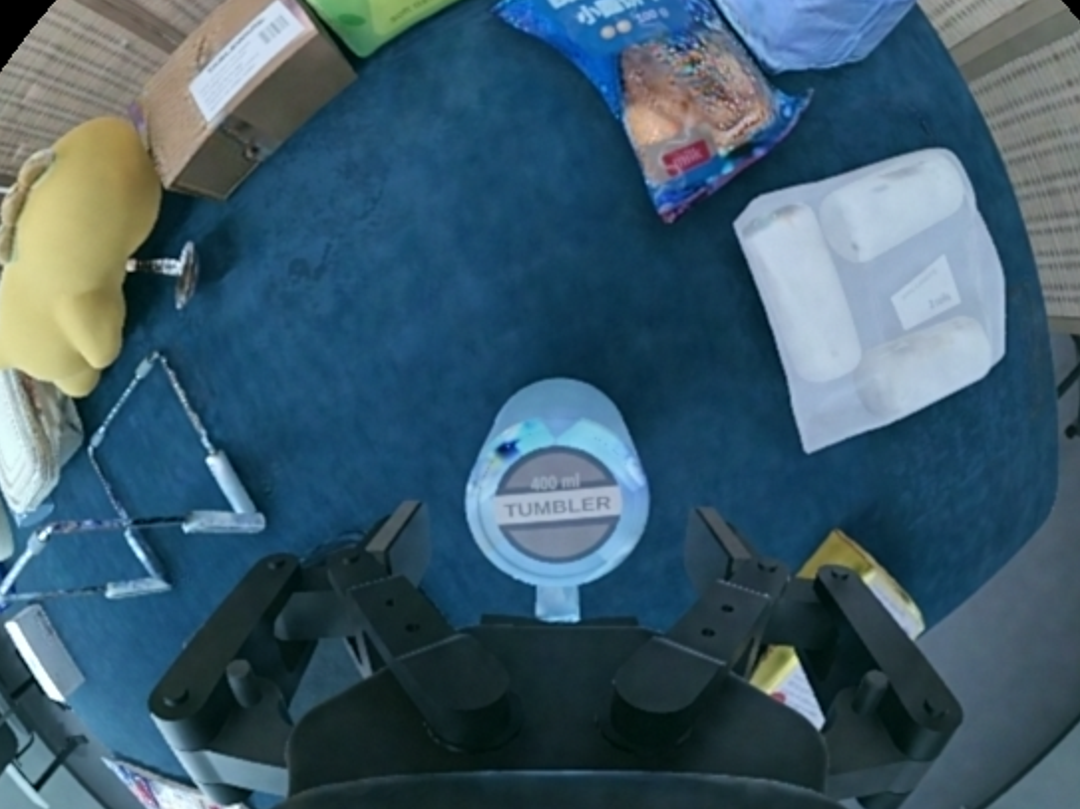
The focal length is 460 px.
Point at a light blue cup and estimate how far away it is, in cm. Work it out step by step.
Pixel: (547, 503)
Endpoints: (487, 441), (630, 552)
Size in pixels = sqrt((630 - 487)^2 + (552 - 441)^2) = 181 px
Physical size ≈ 6.6 cm
Depth = focal length * physical size / size in pixels = 460 * 6.6 / 181 = 16.8 cm
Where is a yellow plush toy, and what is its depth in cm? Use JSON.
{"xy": [74, 332], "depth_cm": 16.8}
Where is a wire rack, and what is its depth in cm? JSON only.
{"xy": [223, 476], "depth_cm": 25.3}
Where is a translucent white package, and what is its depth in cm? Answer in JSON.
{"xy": [832, 287], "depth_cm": 19.4}
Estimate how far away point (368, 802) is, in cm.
2.4
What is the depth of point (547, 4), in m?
0.17
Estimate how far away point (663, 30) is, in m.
0.16
